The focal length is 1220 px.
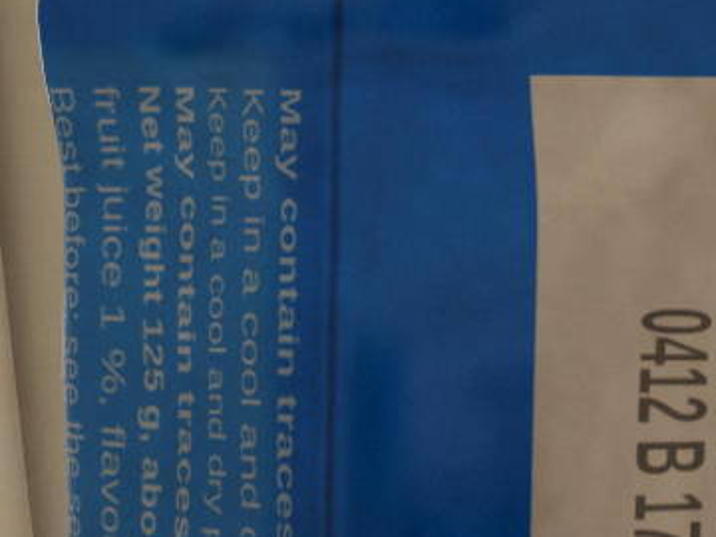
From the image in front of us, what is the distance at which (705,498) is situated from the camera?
81 mm

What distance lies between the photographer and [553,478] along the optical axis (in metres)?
0.079

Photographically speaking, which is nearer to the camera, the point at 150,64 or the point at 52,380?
the point at 150,64

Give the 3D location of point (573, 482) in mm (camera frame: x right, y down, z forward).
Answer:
(14, 14, 79)

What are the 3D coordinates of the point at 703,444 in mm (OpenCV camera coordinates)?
(23, 12, 81)

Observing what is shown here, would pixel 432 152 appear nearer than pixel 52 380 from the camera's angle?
Yes

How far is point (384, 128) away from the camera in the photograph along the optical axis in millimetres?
84

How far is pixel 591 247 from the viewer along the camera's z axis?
0.264ft

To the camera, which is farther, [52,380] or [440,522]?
[52,380]

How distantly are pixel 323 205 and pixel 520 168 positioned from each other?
0.53 inches

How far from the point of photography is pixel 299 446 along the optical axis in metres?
0.080

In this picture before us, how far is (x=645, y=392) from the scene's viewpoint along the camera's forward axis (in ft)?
0.263

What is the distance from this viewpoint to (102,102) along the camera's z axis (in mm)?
88

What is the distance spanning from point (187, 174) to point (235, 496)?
0.023 metres

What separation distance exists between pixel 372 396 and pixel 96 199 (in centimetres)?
2.5

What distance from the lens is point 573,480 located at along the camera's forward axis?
0.079 m
